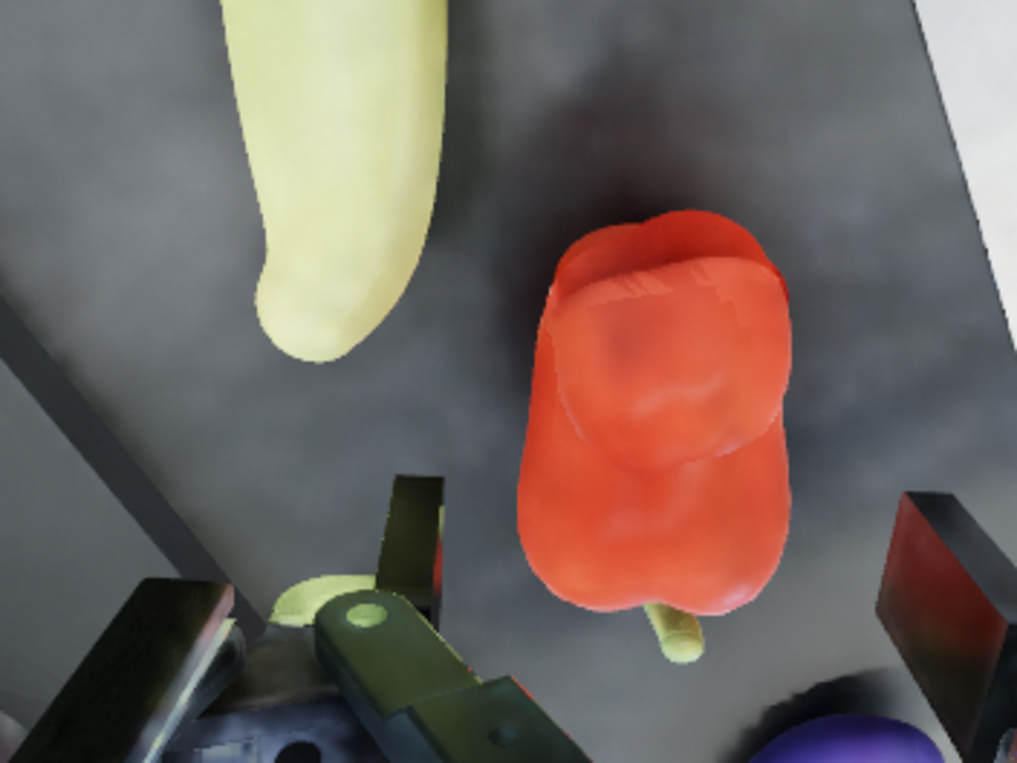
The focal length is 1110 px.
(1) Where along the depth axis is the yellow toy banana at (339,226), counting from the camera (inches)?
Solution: roughly 6.3 inches
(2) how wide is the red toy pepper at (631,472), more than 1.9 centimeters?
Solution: yes
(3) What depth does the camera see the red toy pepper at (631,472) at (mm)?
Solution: roughly 171 millimeters
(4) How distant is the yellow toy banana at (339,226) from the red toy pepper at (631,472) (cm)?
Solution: roughly 5.6 centimeters
